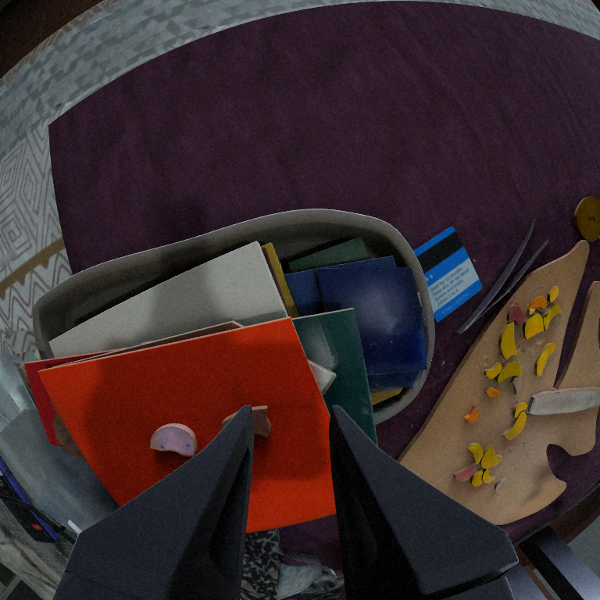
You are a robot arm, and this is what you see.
<question>Is pixel (77, 191) farther from the camera than pixel (349, 374)?
(a) No
(b) Yes</question>
<answer>(b) Yes</answer>
<question>What's the camera's distance to pixel (261, 64)?
(a) 36.6 cm
(b) 18.1 cm</question>
<answer>(b) 18.1 cm</answer>
<question>I'd like the distance from the camera to pixel (338, 287).
(a) 15.8 cm
(b) 28.3 cm
(c) 50.6 cm</question>
<answer>(a) 15.8 cm</answer>
<question>What distance separates pixel (313, 580) from the camera?
(a) 19.4 cm
(b) 31.9 cm</question>
<answer>(a) 19.4 cm</answer>
